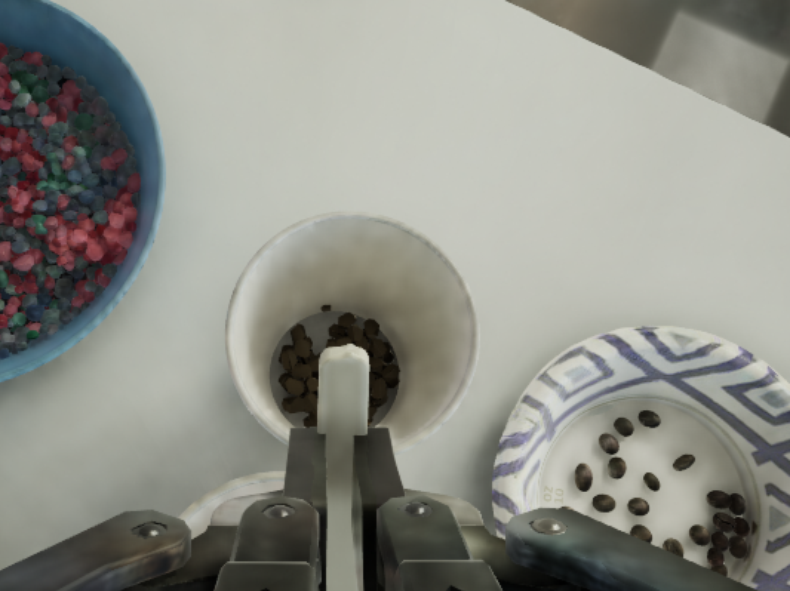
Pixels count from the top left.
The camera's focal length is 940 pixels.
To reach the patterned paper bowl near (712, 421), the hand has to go right.
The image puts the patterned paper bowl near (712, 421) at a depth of 43cm.
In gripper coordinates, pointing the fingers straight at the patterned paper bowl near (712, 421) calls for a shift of 18cm to the right and 7cm down.
